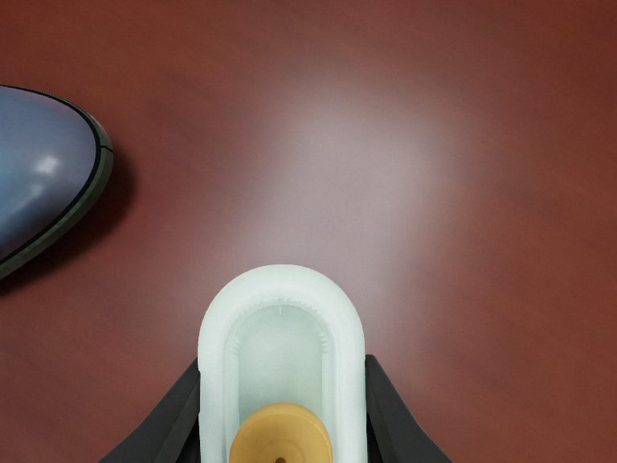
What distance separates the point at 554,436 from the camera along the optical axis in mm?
174

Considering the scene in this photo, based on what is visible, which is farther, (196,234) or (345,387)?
(196,234)

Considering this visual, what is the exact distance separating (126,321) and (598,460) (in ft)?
0.610

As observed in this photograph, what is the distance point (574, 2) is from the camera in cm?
20.0

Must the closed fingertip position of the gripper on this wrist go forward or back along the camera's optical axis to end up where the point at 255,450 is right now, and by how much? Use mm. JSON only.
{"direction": "back", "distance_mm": 19}

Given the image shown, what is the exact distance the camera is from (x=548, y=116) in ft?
0.630

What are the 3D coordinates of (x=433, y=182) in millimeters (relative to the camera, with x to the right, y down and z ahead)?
(51, -20, 187)

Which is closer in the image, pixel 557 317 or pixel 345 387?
pixel 345 387

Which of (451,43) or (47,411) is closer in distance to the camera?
(47,411)

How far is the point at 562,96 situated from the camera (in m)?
0.194

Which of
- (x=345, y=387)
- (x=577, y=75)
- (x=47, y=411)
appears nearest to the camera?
(x=345, y=387)

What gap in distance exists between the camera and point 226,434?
0.382ft

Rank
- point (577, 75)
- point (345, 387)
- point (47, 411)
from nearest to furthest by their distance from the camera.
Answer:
point (345, 387), point (47, 411), point (577, 75)

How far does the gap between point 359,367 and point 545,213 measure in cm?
11.4

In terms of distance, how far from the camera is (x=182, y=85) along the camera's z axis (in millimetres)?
191

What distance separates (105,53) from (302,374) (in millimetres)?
156

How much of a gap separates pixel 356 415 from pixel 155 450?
50 millimetres

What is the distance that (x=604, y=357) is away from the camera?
179mm

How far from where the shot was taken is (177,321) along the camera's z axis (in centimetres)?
17.8

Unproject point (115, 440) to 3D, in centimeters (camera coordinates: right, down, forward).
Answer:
(-7.2, 7.7, 17.1)

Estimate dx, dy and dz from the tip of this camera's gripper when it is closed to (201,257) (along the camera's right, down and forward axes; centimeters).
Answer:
(-3.6, -2.9, 5.0)

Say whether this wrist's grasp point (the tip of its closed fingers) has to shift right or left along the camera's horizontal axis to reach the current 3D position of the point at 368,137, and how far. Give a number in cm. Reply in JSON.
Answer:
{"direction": "right", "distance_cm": 3.1}

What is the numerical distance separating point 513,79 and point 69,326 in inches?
8.07

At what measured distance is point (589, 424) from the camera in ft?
0.574

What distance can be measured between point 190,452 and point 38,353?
0.309 feet

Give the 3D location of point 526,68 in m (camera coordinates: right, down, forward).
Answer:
(0.092, -0.069, 0.195)

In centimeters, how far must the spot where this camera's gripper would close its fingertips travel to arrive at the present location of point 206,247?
6.9
